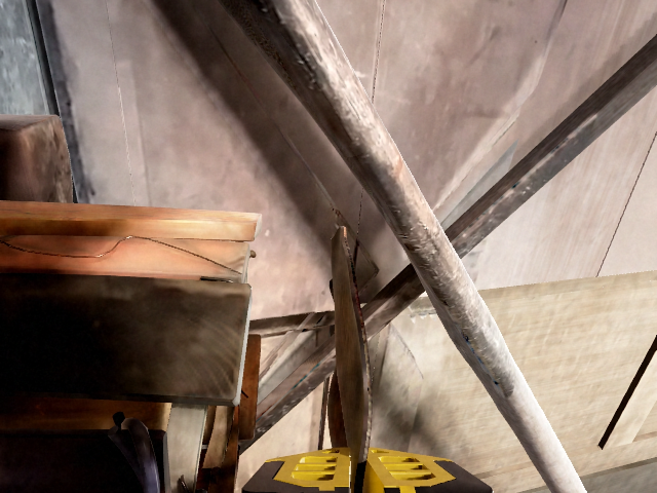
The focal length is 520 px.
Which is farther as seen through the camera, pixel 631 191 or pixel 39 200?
pixel 631 191

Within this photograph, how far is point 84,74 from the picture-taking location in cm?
50.1

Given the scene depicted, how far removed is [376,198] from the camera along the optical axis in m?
0.551

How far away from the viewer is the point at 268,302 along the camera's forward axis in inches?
27.79

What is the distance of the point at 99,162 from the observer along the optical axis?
54.9cm

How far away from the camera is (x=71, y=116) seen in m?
0.518

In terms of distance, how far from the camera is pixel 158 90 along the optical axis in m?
0.526

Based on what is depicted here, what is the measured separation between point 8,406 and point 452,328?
21.08 inches

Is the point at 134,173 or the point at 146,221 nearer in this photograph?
the point at 146,221

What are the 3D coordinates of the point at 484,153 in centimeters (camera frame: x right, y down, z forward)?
(20.0, -12.0, 66.9)

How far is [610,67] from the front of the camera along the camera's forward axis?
650 mm

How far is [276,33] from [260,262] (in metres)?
0.306

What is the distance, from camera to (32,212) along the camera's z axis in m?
0.225

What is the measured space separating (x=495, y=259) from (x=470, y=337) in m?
0.148

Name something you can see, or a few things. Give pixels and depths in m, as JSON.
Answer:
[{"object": "thin brown sheet", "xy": [352, 353], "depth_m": 0.194}]

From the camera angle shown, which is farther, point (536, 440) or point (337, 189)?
point (536, 440)

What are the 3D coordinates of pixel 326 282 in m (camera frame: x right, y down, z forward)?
(-0.002, 0.050, 0.714)

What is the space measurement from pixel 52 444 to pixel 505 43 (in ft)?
1.977
